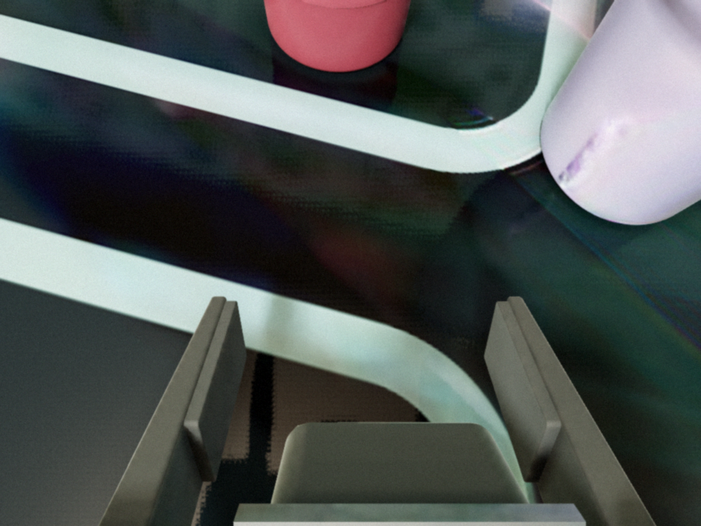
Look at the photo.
How far from the camera would you say the spot at pixel (553, 353) is? A rough figure will do.
The spot at pixel (553, 353) appears at a camera distance of 0.11 m.
How far away from the viewer does the spot at pixel (660, 513) sit? A rough figure will do.
From the viewpoint of this photo, the spot at pixel (660, 513) is 0.16 m away.
Any idea how far the spot at pixel (270, 358) is from the spot at pixel (647, 99)? A rough figure will do.
The estimated distance from the spot at pixel (647, 99) to the spot at pixel (270, 358) is 0.15 m.
What's the depth of the spot at pixel (393, 45) in this frame? A rough figure will do.
Relative to the camera, the spot at pixel (393, 45) sits at a depth of 0.21 m.
What's the camera depth reading for the spot at pixel (403, 183)? A rough figure will do.
The camera is separated from the spot at pixel (403, 183) by 0.20 m.
What distance is the spot at pixel (270, 358) from the camera at? A rough figure will do.
The distance from the camera to the spot at pixel (270, 358) is 0.17 m.
The spot at pixel (263, 68) vs the spot at pixel (647, 99), which is nearer the lens?
The nearer to the camera, of the spot at pixel (263, 68) and the spot at pixel (647, 99), is the spot at pixel (647, 99).
So how far is the spot at pixel (393, 45) from the spot at pixel (553, 353)? A rough figure will do.
The direct distance between the spot at pixel (393, 45) and the spot at pixel (553, 353) works out to 0.16 m.
